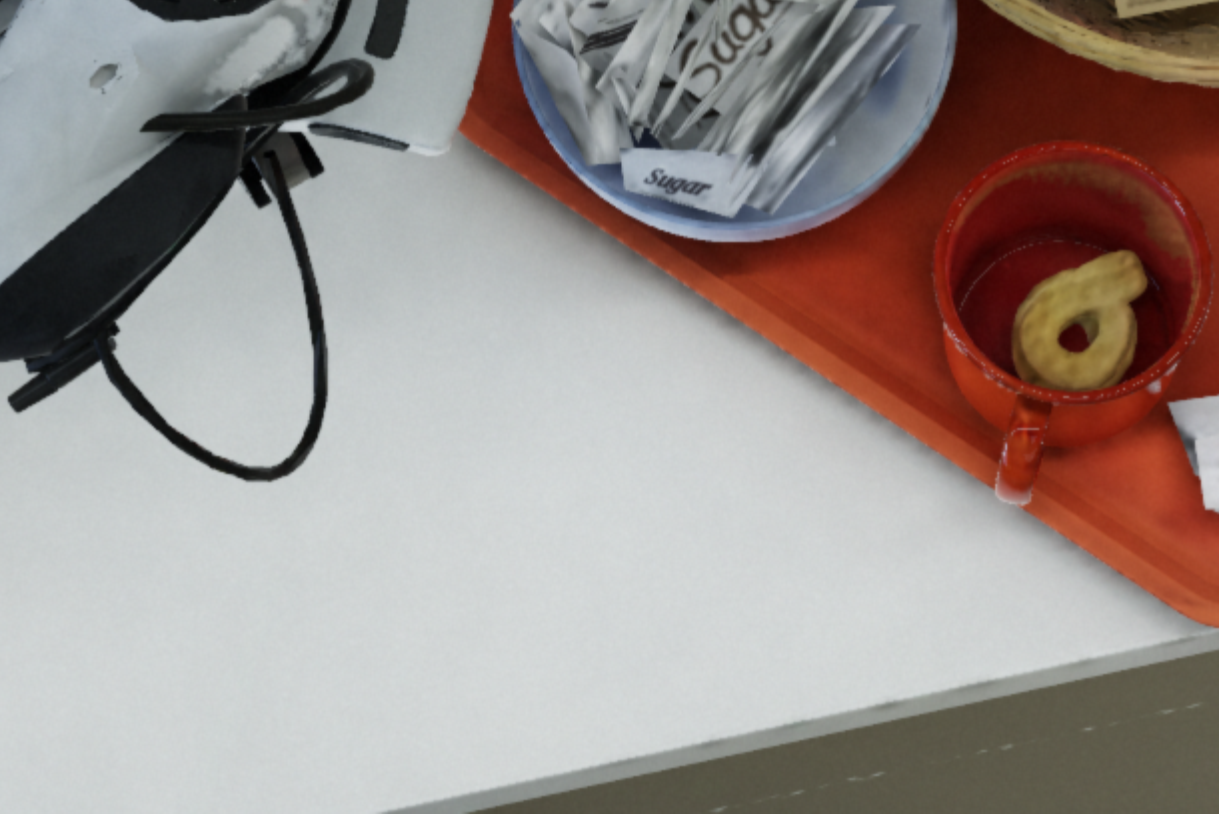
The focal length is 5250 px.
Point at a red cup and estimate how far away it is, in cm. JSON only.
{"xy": [1086, 197], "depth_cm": 177.7}
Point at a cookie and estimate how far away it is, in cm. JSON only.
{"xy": [1116, 281], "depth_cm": 178.7}
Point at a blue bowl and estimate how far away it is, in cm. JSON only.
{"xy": [772, 63], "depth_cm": 176.4}
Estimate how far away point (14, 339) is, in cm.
144.7
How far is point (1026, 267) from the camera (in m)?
1.808
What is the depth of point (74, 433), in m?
1.800
